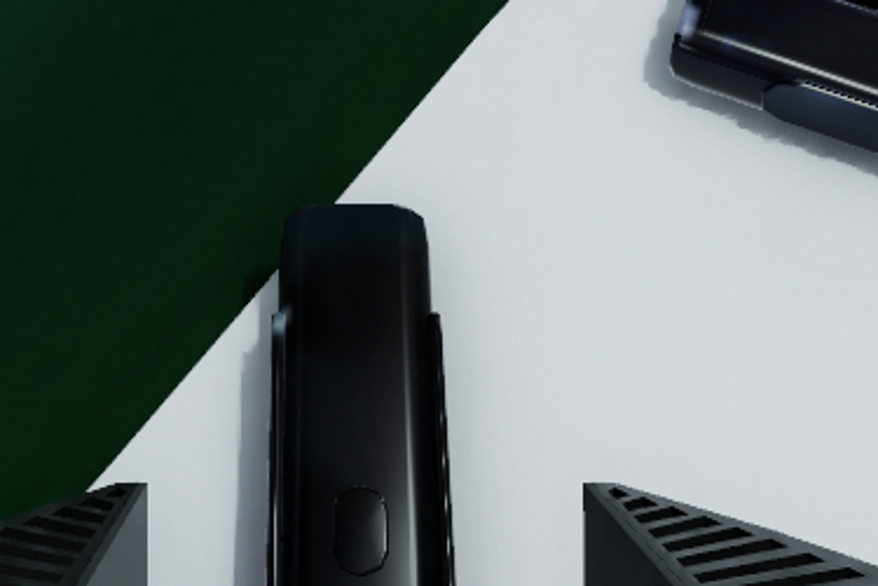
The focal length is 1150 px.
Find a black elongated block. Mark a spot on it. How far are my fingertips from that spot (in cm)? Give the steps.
Where the fingertips would meet: pixel (364, 574), depth ~ 15.6 cm
Black elongated block: pixel (373, 507), depth ~ 18.2 cm
Forward = object depth - fingertip depth = 18.2 - 15.6 = 2.6 cm
Right of the fingertips ~ 0.2 cm
Down from the fingertips ~ -0.1 cm
Straight-line distance = sqrt(forward**2 + right**2 + down**2) = sqrt(2.6**2 + 0.2**2 + (-0.1)**2) = 2.6 cm
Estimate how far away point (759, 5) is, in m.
0.231
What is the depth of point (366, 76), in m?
0.254
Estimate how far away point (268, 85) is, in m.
0.253
